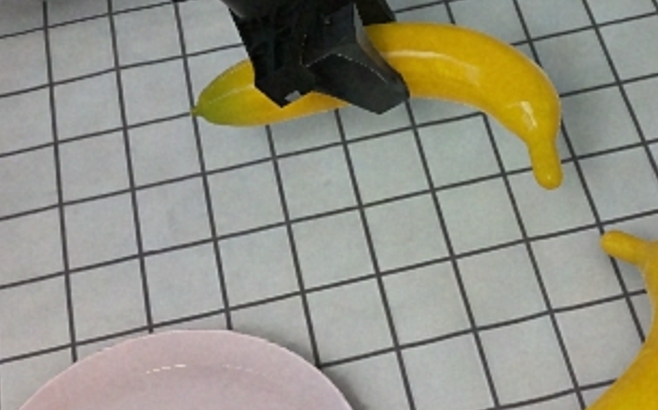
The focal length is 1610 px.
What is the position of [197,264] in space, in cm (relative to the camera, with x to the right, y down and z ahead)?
(-6.8, 3.1, 84.9)

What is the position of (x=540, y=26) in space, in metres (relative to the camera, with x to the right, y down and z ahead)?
(0.123, -0.104, 0.929)

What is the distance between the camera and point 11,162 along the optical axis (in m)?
0.914

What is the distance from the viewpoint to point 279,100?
28.66 inches

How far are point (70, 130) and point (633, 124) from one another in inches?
12.49

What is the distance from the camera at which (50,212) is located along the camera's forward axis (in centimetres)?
88.5

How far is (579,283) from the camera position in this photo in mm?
807

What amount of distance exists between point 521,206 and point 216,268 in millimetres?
162

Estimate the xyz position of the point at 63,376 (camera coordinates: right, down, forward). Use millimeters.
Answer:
(-127, 82, 789)

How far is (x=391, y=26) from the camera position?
2.607 ft

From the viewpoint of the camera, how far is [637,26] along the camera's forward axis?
0.919 metres

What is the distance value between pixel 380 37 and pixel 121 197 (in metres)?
0.184

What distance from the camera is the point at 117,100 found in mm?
934

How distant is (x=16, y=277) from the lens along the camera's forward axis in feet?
2.820

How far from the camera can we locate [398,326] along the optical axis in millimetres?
805
